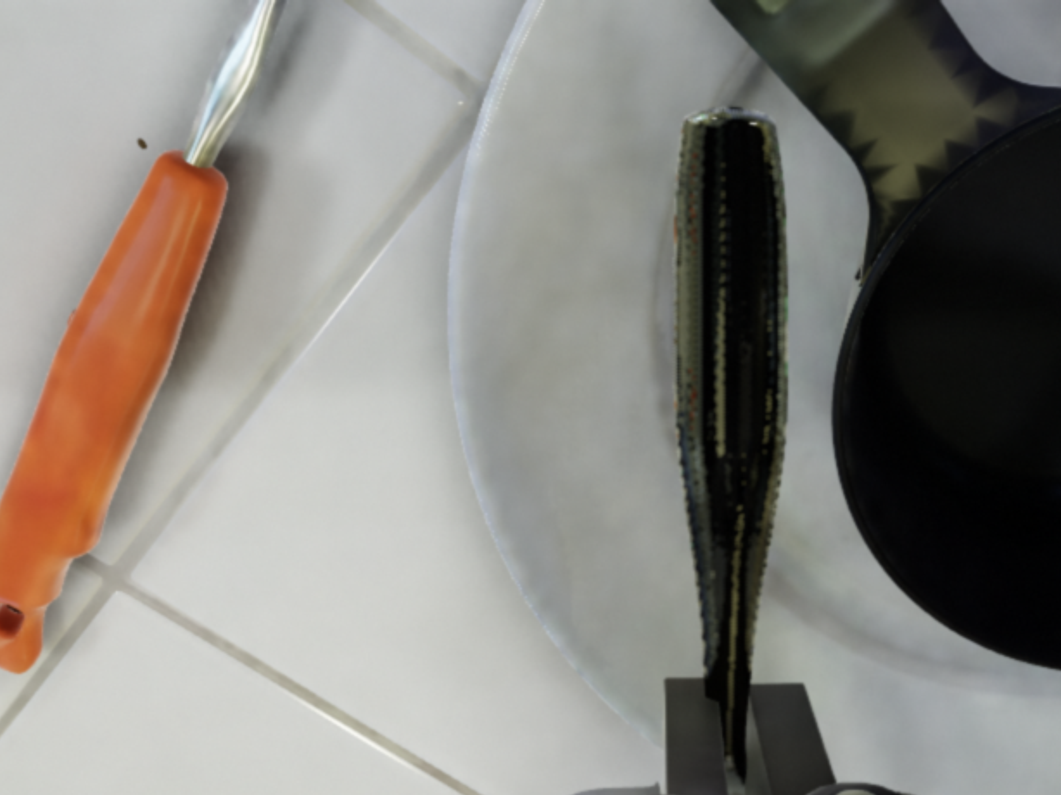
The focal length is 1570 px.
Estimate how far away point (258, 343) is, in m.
0.264
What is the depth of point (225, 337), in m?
0.263
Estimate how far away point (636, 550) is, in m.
0.261
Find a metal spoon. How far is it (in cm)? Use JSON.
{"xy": [712, 417], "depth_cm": 17.8}
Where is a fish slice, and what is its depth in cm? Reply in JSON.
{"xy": [66, 436], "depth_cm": 25.4}
